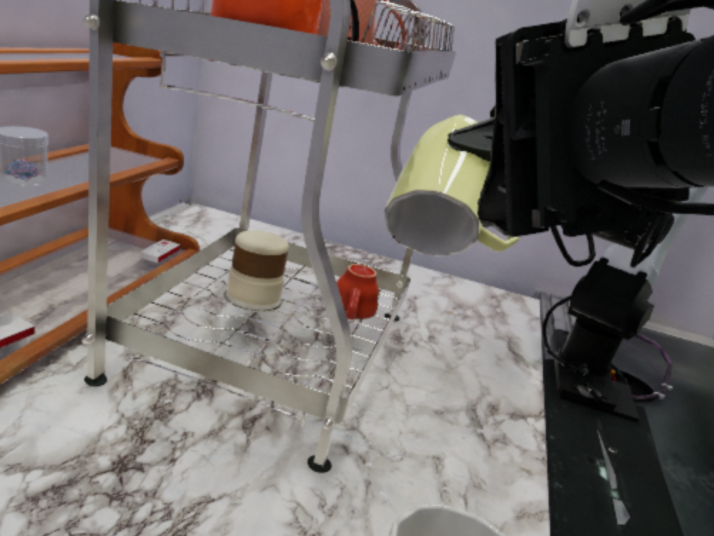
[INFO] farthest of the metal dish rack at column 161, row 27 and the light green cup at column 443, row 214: light green cup
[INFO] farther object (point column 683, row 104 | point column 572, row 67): point column 572, row 67
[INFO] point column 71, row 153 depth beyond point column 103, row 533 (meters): 0.401
